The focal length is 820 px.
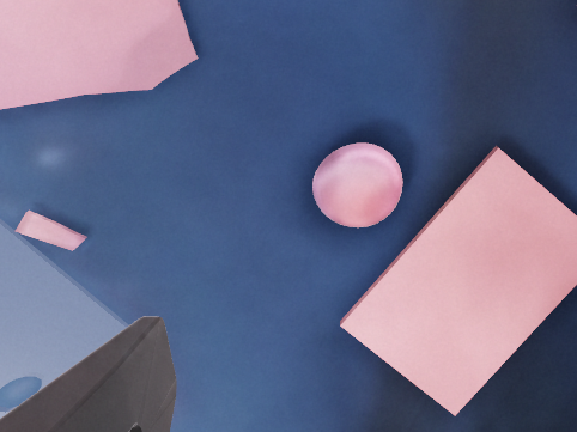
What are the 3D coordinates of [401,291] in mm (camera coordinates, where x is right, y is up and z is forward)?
(26, -17, 183)

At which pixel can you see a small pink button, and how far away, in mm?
[360,184], 173 mm

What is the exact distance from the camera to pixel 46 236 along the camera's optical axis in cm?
18.6

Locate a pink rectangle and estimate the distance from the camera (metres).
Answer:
[442,277], 0.182 metres

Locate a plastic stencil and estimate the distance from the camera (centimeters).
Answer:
[29, 332], 19.1 centimeters

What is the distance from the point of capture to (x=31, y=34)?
17.6 cm

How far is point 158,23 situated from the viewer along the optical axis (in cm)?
17.4

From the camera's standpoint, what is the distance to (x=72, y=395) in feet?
0.30

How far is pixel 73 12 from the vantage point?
0.17 metres

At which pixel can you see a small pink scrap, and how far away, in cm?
[54, 232], 18.6 cm

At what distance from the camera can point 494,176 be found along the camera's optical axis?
6.90 inches

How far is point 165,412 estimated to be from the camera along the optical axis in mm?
118

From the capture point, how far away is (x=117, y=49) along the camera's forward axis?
0.577 ft

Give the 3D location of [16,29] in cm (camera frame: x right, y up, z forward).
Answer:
(-5.6, 3.9, 17.6)
